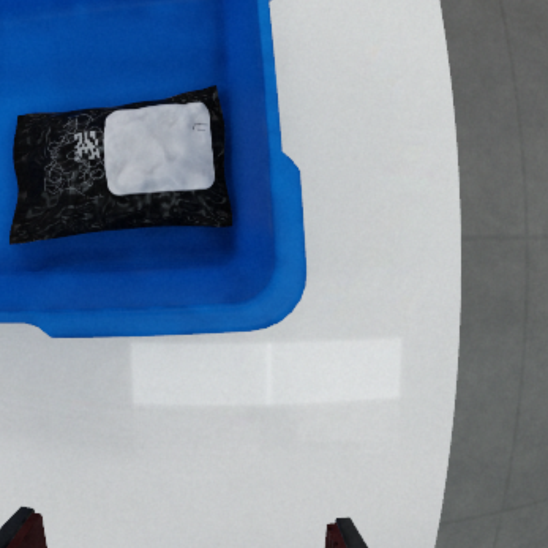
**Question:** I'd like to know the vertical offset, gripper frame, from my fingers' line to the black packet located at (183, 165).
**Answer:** Should be 13.8 cm up.

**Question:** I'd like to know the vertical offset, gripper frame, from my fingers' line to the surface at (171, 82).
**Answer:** Should be 19.4 cm up.

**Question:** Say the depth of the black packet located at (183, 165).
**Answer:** 26.5 cm.

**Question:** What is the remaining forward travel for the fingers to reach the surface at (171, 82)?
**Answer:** Around 14.4 cm forward.

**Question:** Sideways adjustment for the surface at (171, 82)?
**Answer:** From here, 2.1 cm to the left.

